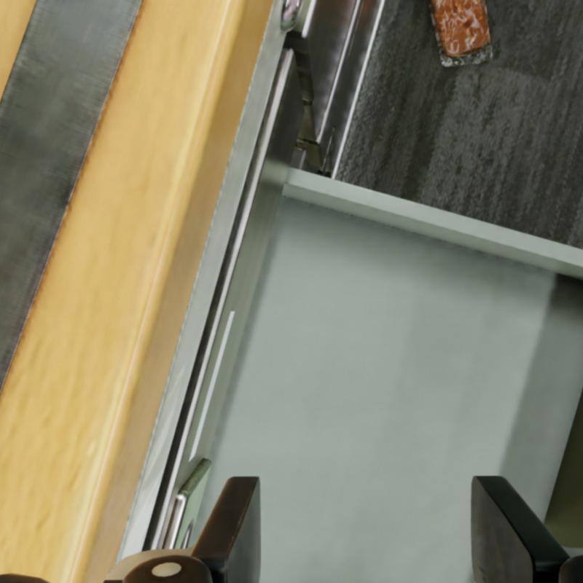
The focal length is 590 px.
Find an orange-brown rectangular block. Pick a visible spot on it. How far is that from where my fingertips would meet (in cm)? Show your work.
Where the fingertips would meet: at (366, 521), depth ≈ 12.8 cm
Orange-brown rectangular block: at (455, 33), depth ≈ 108.7 cm
Ahead = object depth - fingertip depth = 108.7 - 12.8 = 95.9 cm
Right of the fingertips ≈ 21.8 cm
Down from the fingertips ≈ -52.1 cm
Straight-line distance = √(ahead² + right² + down²) = √(95.9² + 21.8² + (-52.1)²) = 111.3 cm
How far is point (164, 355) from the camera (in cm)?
17.9
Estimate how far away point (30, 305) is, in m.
0.154
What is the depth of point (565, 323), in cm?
40.0
